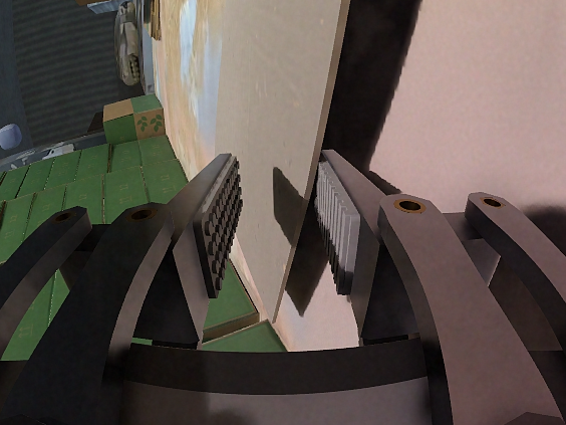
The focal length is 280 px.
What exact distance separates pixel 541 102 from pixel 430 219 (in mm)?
48

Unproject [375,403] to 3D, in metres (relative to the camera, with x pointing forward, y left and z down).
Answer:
(0.020, -0.008, 0.017)

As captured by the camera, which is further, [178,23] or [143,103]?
[143,103]

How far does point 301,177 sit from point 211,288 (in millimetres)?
52

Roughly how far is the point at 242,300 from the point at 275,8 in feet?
0.936

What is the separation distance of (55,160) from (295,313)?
779 millimetres

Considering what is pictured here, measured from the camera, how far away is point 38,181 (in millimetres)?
516

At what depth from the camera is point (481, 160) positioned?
0.212ft

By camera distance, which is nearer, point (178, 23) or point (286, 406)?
point (286, 406)

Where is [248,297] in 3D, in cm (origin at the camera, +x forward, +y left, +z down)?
(31.1, 3.9, 9.8)

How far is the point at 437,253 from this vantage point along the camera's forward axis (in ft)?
0.107

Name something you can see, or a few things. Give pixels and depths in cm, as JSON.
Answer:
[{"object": "packed carton", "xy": [4, 238], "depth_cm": 34.6}, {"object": "green brown box", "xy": [151, 121], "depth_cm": 72.8}]

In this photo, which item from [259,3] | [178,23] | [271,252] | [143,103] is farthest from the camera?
[143,103]

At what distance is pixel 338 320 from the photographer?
15.3 cm

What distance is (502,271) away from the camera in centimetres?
6.4

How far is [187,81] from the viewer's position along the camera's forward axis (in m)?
0.369

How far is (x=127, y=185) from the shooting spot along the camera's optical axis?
0.504 meters

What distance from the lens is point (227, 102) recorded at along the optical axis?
19.6 cm
